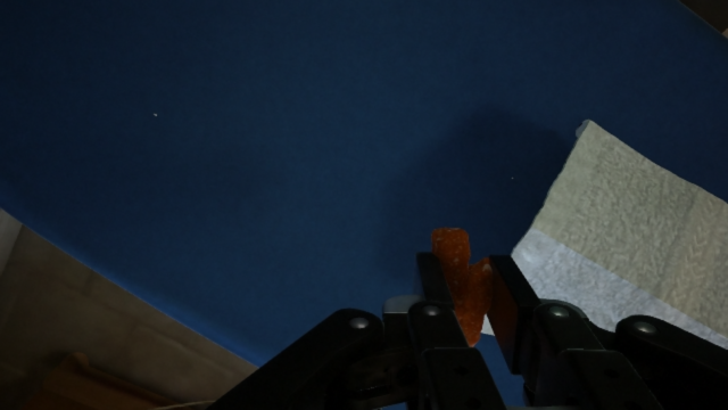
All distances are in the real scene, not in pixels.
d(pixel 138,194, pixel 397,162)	0.17 m
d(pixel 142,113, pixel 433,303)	0.25 m
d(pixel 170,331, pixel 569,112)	1.31 m
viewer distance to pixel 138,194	0.32 m
